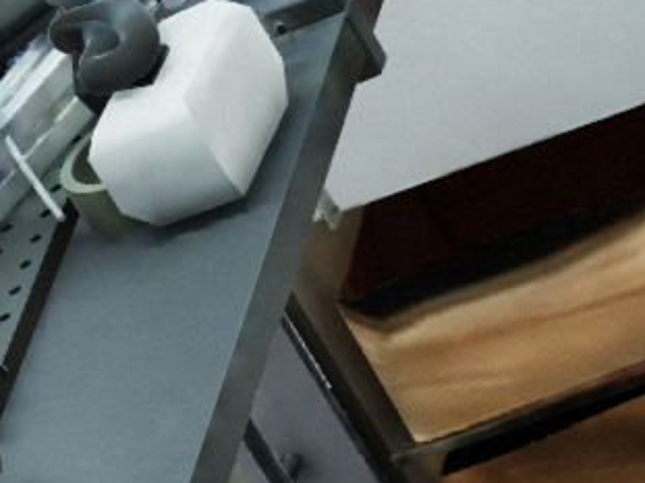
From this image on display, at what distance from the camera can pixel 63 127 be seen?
272.3 centimetres

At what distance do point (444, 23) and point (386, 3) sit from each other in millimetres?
39

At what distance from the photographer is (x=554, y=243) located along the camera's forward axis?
10.666 ft

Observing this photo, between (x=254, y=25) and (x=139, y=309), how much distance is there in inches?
7.35

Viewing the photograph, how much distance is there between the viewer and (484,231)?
3.51 meters

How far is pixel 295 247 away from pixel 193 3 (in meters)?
0.32

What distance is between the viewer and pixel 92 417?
2.47 m

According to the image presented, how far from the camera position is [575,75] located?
3.14m

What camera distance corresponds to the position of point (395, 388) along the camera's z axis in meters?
3.32

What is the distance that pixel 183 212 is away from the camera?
260.2 centimetres

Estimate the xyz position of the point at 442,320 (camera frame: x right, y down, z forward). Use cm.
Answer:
(8.1, 5.3, 328.8)

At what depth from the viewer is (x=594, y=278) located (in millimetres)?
3255

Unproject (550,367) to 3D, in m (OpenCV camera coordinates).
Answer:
(0.153, 0.085, 3.289)

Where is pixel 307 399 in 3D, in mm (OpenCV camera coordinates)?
(-10, 107, 3325)

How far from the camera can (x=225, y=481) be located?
7.860ft
